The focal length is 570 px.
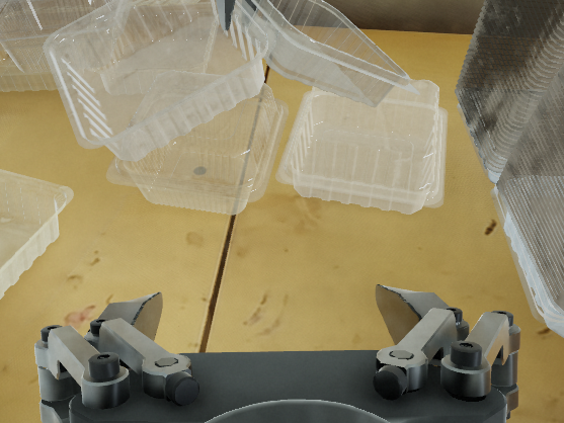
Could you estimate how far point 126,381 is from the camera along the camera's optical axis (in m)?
0.12

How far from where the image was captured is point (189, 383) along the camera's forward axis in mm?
119

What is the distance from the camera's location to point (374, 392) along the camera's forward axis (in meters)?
0.13

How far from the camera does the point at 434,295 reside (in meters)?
0.20

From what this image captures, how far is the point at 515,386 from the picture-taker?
0.542 feet

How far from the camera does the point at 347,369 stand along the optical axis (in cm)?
13.7

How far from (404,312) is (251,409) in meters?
0.11

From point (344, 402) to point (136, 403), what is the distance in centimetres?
4.4

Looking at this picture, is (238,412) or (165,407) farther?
(165,407)

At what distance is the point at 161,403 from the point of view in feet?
0.39

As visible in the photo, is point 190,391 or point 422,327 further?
point 422,327

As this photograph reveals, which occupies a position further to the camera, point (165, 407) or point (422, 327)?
point (422, 327)

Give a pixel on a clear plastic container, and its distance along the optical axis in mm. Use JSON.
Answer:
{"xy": [140, 74], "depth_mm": 317}

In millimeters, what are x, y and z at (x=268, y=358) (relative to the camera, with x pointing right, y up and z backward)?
(-3, -37, -142)

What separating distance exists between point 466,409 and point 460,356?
0.01m

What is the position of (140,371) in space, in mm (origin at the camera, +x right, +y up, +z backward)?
(-33, -37, -131)

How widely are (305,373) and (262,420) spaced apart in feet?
0.15

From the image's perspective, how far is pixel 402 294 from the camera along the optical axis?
0.651 ft
